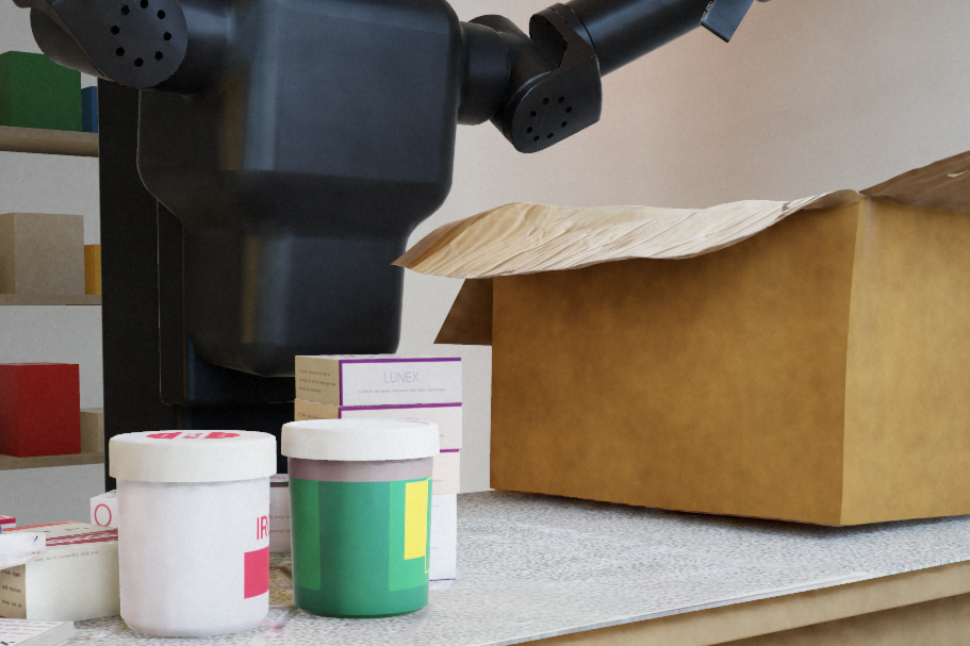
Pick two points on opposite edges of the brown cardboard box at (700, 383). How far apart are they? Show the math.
Real size ≈ 22.0 cm
Edges: (680, 208), (715, 513)
Size in the image = √((715 − 680)² + (513 − 208)²) = 307 px
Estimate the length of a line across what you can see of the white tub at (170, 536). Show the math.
Real size ≈ 7.4 cm
Edges: (192, 482), (194, 636)
Size in the image = √((194 − 192)² + (636 − 482)²) = 154 px
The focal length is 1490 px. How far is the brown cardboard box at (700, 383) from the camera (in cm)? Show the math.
Distance from the camera = focal length × real size / size in the image = 1490 × 22.0 / 307 = 106.8 cm
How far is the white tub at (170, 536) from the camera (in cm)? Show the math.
Distance from the camera = focal length × real size / size in the image = 1490 × 7.4 / 154 = 71.6 cm
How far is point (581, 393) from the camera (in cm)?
117.1
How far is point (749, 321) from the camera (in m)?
1.05
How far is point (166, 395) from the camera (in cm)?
145.5
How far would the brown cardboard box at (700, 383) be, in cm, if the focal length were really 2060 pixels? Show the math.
Distance from the camera = focal length × real size / size in the image = 2060 × 22.0 / 307 = 147.6 cm
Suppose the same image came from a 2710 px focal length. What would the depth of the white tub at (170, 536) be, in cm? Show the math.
Distance from the camera = focal length × real size / size in the image = 2710 × 7.4 / 154 = 130.2 cm
